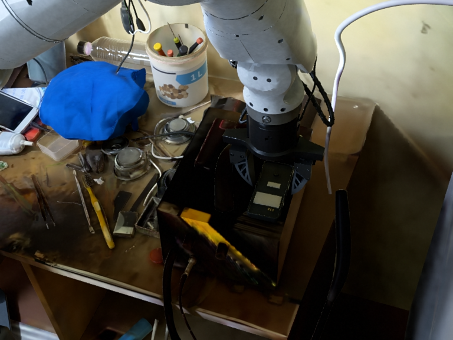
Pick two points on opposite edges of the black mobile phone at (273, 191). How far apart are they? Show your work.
True size ≈ 5.2 cm
Edges: (255, 186), (286, 195)
Size in the image = √((286 - 255)² + (195 - 186)²) = 32 px
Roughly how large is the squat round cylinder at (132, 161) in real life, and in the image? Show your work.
True size ≈ 7.1 cm
Edges: (114, 173), (145, 154)
Size in the image = √((145 - 114)² + (173 - 154)²) = 36 px
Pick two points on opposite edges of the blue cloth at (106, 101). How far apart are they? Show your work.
True size ≈ 21.2 cm
Edges: (40, 101), (149, 101)
Size in the image = 149 - 40 = 109 px
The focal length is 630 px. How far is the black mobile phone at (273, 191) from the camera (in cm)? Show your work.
Depth = focal length · true size / size in the image = 630 · 5.2 / 32 = 102.4 cm
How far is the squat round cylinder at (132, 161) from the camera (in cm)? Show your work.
Depth = focal length · true size / size in the image = 630 · 7.1 / 36 = 124.2 cm
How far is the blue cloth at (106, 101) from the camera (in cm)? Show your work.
Depth = focal length · true size / size in the image = 630 · 21.2 / 109 = 122.5 cm
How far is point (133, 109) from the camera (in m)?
1.229
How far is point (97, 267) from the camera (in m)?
1.072
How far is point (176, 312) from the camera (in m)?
1.440
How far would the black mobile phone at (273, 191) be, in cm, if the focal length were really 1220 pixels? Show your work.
Depth = focal length · true size / size in the image = 1220 · 5.2 / 32 = 198.2 cm
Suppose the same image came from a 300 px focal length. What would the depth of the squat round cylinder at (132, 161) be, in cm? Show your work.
Depth = focal length · true size / size in the image = 300 · 7.1 / 36 = 59.2 cm
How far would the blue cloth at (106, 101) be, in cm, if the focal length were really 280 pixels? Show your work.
Depth = focal length · true size / size in the image = 280 · 21.2 / 109 = 54.5 cm
